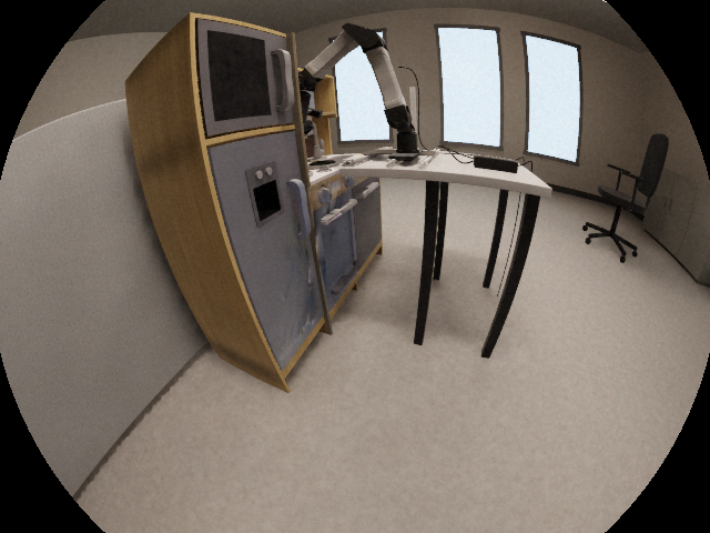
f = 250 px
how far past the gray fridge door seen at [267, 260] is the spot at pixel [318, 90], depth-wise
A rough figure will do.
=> 52 cm.
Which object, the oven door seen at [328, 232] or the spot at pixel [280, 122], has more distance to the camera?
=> The oven door seen at [328, 232].
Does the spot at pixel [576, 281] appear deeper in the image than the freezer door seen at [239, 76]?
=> Yes.
